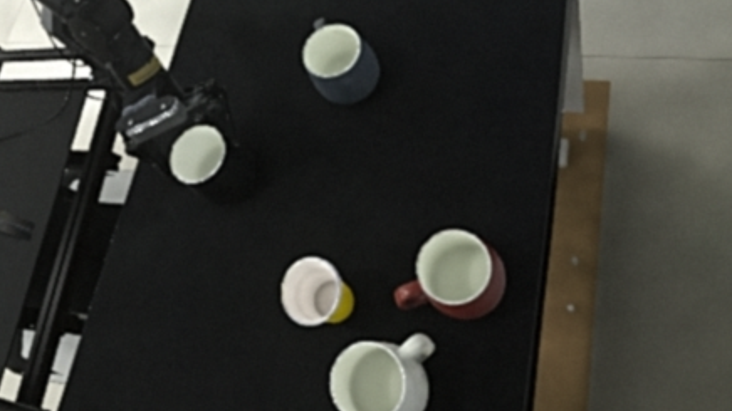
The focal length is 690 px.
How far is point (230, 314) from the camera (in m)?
0.907
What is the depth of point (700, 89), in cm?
151.9
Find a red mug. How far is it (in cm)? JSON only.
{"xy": [455, 275], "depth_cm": 81.4}
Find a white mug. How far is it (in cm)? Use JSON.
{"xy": [390, 396], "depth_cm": 78.7}
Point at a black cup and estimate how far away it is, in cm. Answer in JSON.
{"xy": [230, 165], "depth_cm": 91.9}
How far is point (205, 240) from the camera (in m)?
0.967
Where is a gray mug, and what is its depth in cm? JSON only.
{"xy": [324, 54], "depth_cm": 98.3}
